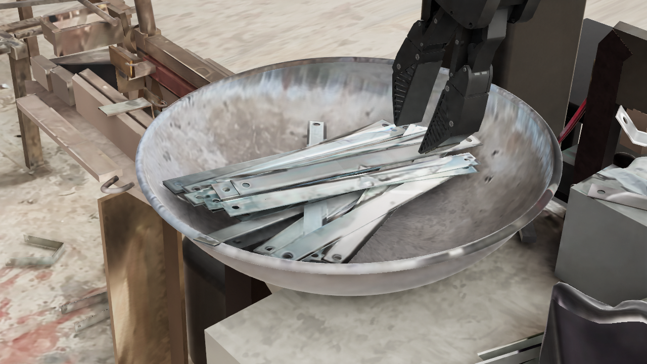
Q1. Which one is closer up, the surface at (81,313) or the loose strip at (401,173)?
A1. The loose strip at (401,173)

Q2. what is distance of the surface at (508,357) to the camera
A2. 61.4 centimetres

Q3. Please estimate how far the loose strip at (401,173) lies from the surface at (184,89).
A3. 37.4 centimetres

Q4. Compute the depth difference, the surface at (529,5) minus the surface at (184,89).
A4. -37.9 centimetres

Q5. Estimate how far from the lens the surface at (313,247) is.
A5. 66.5 centimetres

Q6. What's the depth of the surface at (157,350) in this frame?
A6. 139.3 centimetres

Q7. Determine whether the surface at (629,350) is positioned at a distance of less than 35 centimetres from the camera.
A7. No

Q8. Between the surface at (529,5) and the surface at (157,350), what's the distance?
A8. 91.8 centimetres

